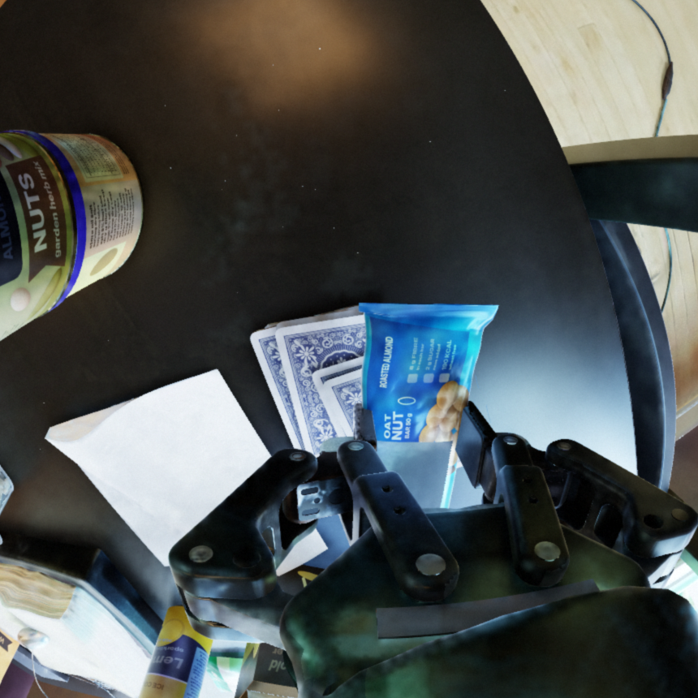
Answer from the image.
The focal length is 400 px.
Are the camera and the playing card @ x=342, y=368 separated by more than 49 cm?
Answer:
No
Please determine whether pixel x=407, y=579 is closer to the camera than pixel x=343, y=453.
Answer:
Yes
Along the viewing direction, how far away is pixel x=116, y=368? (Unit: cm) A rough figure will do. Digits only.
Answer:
22
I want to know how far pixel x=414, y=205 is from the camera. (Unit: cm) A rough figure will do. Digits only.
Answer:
19
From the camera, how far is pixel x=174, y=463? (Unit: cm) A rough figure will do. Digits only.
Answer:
25
